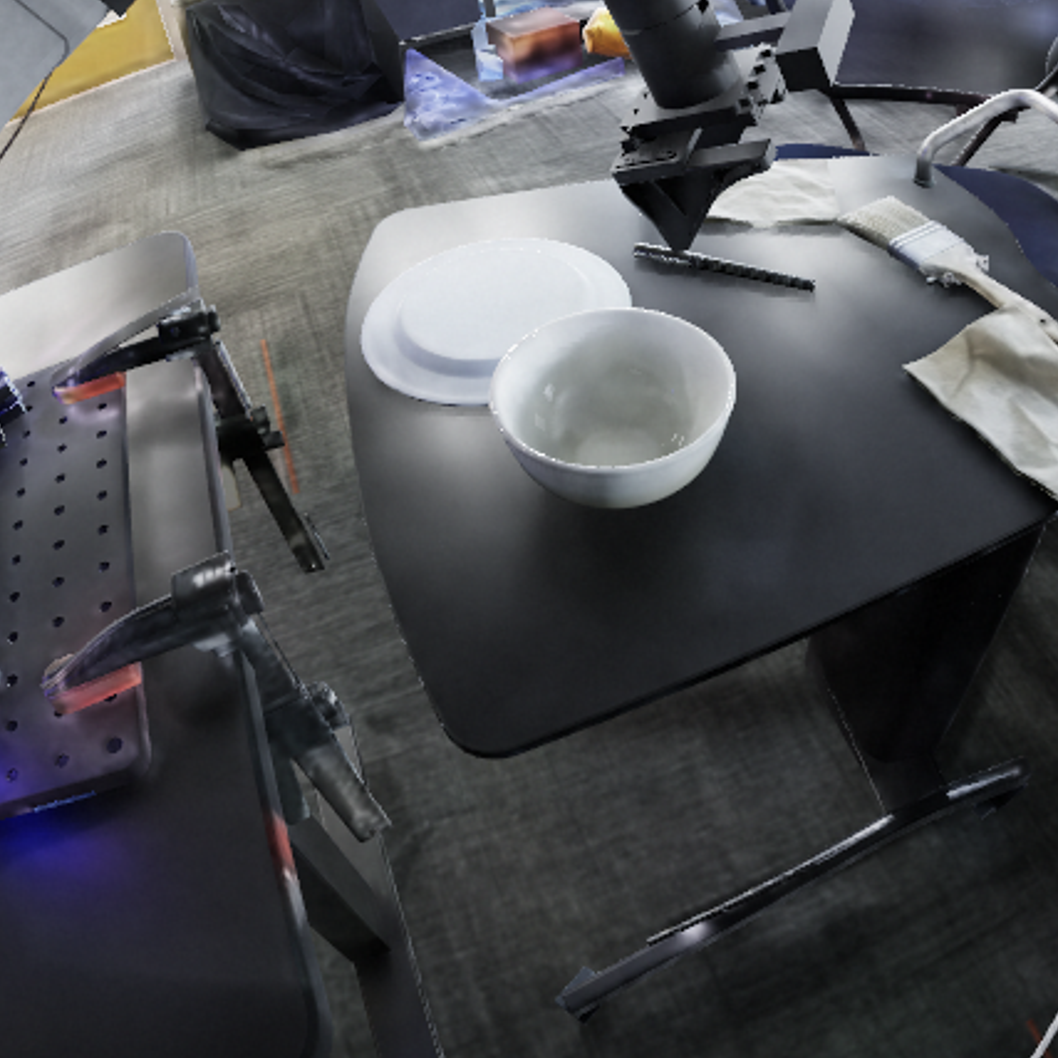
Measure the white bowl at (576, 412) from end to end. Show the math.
Physical span ≈ 12.7 cm
Edge pixels: (490, 407), (732, 407)
Span in the image = 732 - 490 = 242 px
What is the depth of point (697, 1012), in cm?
92.1
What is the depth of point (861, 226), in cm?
65.8
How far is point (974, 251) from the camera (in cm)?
64.2
